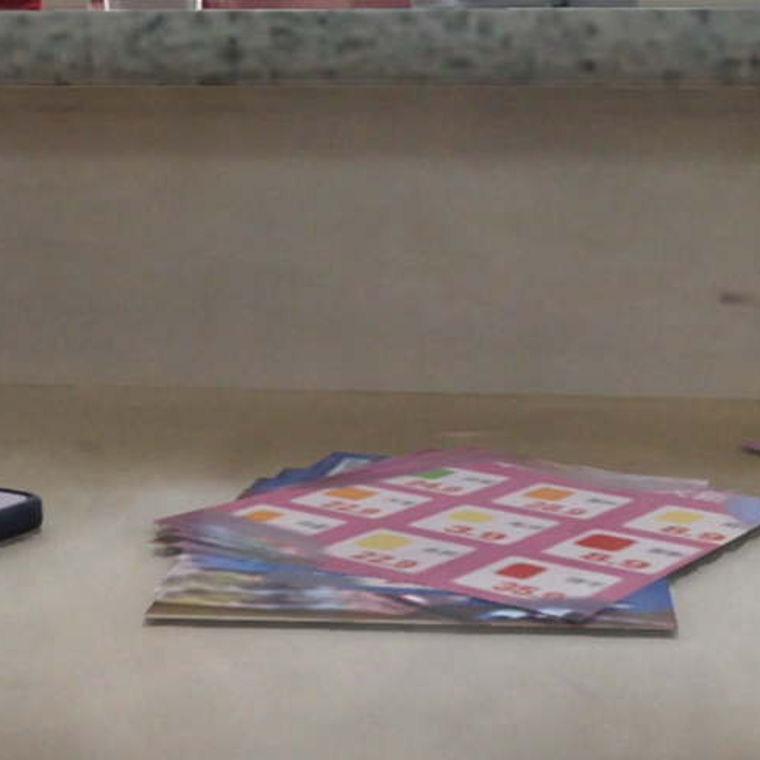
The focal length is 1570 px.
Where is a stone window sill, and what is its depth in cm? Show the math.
Position in the image: (678, 33)
Edges: (416, 9), (416, 87)
Apparent span = 87 − 9 = 78 px
Physical span ≈ 3.2 cm
Depth = focal length × physical span / apparent span = 1570 × 3.2 / 78 = 64.4 cm
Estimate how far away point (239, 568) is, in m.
0.427
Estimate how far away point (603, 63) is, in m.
0.651
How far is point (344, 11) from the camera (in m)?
0.658
